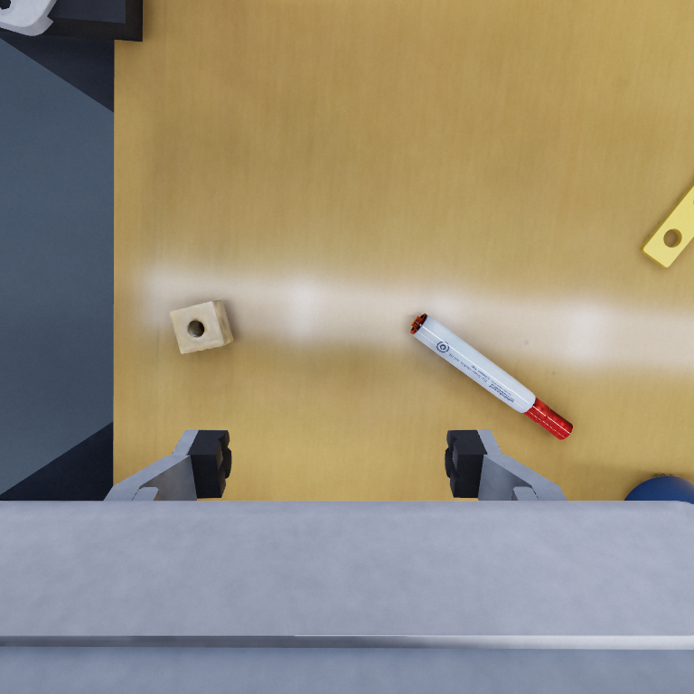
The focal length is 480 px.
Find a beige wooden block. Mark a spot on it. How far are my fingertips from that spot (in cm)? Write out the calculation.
Where the fingertips would meet: pixel (338, 443), depth ~ 17.7 cm
Beige wooden block: pixel (209, 317), depth ~ 32.0 cm
Forward = object depth - fingertip depth = 32.0 - 17.7 = 14.3 cm
Right of the fingertips ~ -8.8 cm
Down from the fingertips ~ -5.5 cm
Distance = sqrt(forward**2 + right**2 + down**2) = sqrt(14.3**2 + (-8.8)**2 + (-5.5)**2) = 17.7 cm
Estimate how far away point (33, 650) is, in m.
0.090
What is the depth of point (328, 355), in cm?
34.9
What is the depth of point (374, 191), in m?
0.330
